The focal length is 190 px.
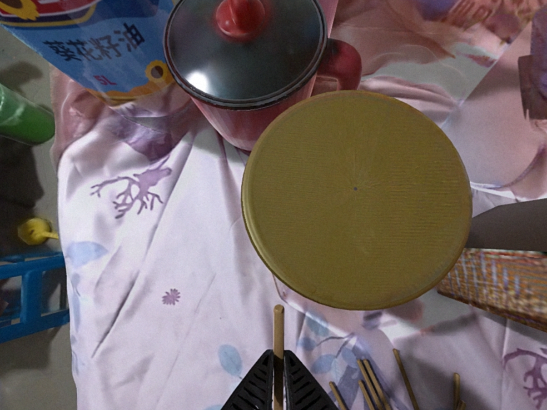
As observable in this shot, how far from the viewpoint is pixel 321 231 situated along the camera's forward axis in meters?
0.101

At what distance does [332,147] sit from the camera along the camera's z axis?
0.109 m

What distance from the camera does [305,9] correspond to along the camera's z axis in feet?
0.593

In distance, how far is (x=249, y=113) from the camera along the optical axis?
182 mm

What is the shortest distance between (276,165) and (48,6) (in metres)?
0.240

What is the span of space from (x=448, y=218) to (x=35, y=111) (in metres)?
1.879

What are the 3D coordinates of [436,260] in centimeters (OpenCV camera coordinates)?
(8.5, 2.9, 9.6)

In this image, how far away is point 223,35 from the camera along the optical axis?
170 mm

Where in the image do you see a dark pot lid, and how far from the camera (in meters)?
(284,28), 0.172 meters

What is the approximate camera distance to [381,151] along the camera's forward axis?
0.107 metres

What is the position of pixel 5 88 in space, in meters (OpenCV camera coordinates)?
(-1.419, -0.622, 1.005)

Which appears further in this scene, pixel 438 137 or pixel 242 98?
pixel 242 98

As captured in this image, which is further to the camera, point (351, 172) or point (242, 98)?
point (242, 98)

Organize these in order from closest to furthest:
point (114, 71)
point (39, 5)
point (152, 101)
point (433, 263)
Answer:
point (433, 263) < point (39, 5) < point (114, 71) < point (152, 101)

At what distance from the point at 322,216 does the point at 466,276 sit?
209mm

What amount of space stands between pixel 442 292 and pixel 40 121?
6.342 feet

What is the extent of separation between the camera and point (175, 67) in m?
0.181

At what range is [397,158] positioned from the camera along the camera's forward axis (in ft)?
0.348
